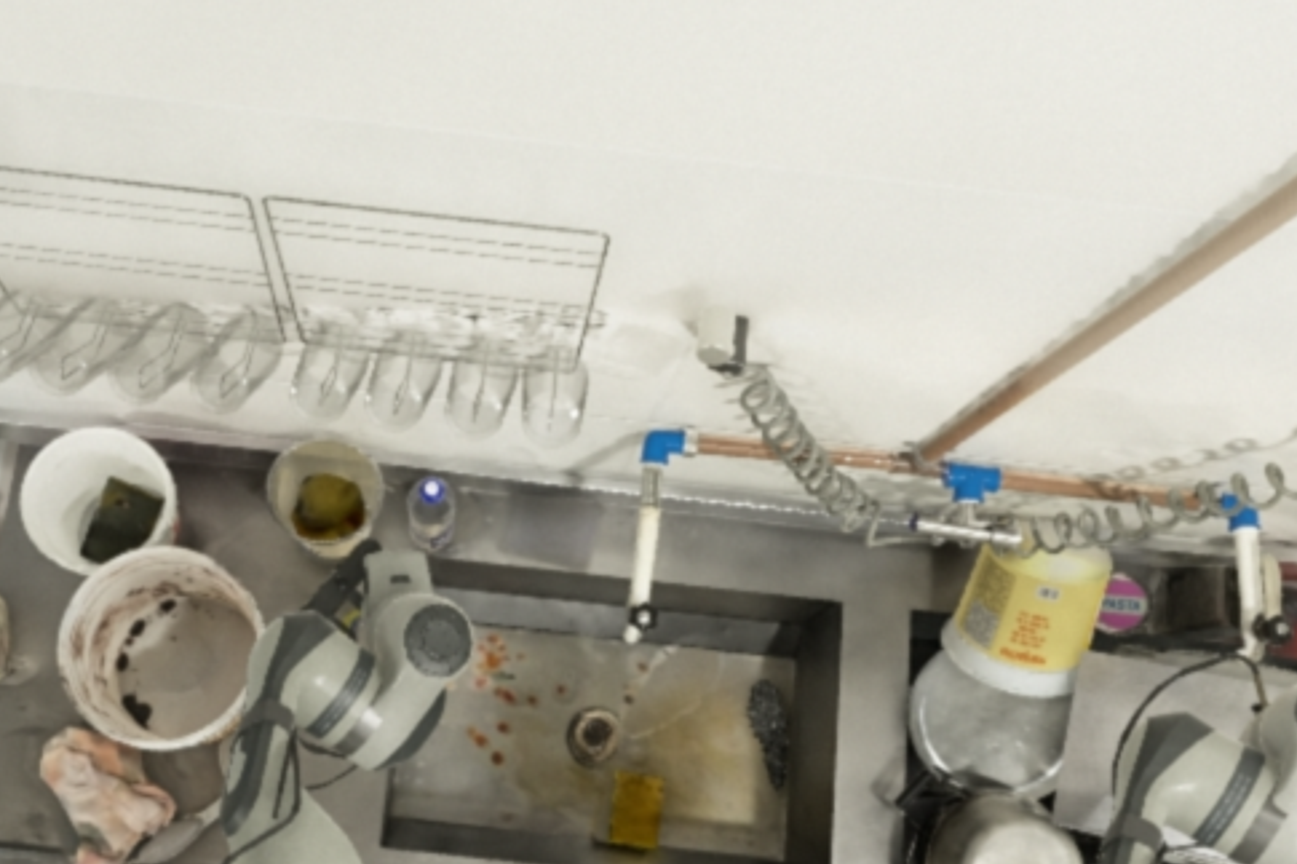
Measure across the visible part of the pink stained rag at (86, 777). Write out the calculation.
Physical size: about 17.2 cm
Opposite edges: (59, 733), (131, 847)
Apparent size = sqrt((131 - 59)^2 + (847 - 733)^2) = 135 px
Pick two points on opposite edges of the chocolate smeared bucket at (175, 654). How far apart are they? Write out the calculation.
Physical size: about 23.7 cm
Opposite edges: (131, 744), (182, 548)
Apparent size = sqrt((182 - 131)^2 + (744 - 548)^2) = 203 px
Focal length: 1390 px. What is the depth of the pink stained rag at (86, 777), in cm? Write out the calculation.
Distance = focal length * physical size / apparent size = 1390 * 17.2 / 135 = 177.1 cm
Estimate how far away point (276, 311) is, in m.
1.36
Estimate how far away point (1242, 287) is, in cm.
111.4
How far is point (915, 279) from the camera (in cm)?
116.1
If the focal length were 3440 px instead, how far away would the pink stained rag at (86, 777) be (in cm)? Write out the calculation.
Distance = focal length * physical size / apparent size = 3440 * 17.2 / 135 = 438.3 cm
